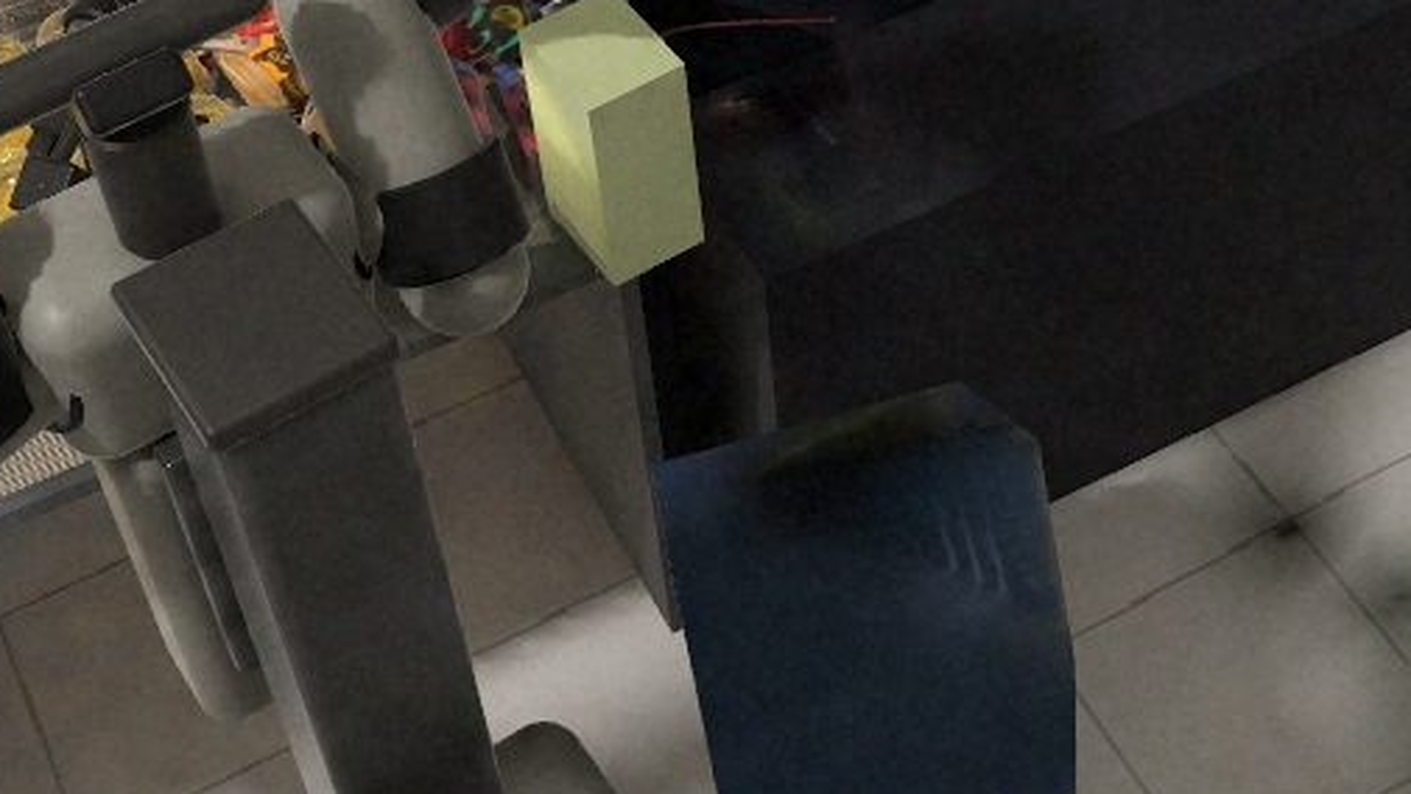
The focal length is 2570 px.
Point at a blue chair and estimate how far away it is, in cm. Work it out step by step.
Location: (926, 714)
Opposite edges: (707, 750), (1075, 675)
Span in the image = sqrt((1075 - 707)^2 + (750 - 675)^2) = 376 px
Real span ≈ 30.5 cm
Distance = focal length * real span / span in the image = 2570 * 30.5 / 376 = 208.5 cm
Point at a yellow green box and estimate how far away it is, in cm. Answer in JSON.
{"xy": [610, 93], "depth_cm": 191.2}
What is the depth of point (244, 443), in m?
1.312
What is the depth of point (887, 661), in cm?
211.2
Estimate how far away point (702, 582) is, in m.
2.172
